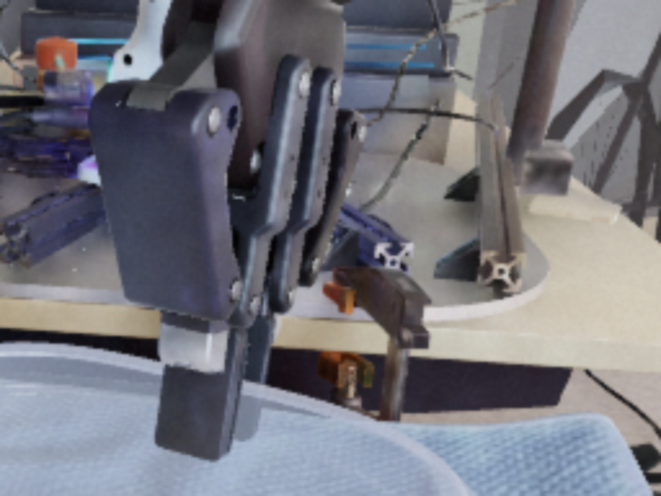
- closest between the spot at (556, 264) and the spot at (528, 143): The spot at (556, 264)
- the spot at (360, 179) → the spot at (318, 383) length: 269 mm
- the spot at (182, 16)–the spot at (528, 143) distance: 702 mm
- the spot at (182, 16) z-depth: 241 mm
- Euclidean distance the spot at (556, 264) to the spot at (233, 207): 541 mm
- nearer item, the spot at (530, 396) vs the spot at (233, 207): The spot at (233, 207)
